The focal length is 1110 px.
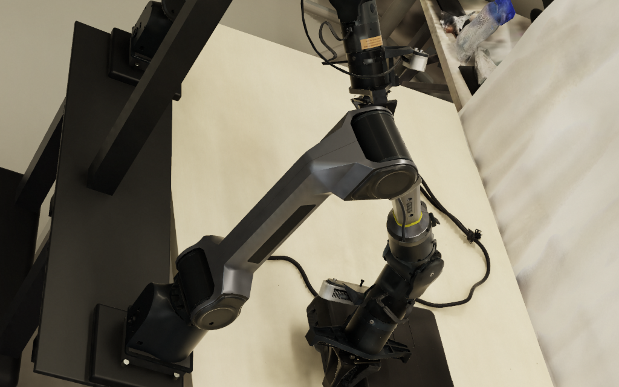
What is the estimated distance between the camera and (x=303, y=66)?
217.7 cm

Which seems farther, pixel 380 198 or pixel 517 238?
pixel 517 238

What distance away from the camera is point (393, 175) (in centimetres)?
123.6

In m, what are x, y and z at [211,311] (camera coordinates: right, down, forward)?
(-0.119, 0.143, 1.345)

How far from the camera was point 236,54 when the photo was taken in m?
2.086

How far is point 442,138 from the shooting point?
2.266 metres

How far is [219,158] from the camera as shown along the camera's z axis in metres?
1.858

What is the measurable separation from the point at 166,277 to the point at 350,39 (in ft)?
1.428

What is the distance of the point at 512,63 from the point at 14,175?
3.248 ft

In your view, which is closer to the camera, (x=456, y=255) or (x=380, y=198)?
(x=380, y=198)

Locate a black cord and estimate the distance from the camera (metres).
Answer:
(469, 233), 2.050 metres

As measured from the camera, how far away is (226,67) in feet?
6.697

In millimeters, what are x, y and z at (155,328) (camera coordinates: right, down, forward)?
(-192, 168, 1390)

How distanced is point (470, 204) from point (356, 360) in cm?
72.6

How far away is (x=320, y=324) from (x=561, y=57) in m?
0.793

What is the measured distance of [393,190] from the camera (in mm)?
1260

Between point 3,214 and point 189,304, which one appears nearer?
point 189,304

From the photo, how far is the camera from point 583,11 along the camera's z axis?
2074 mm
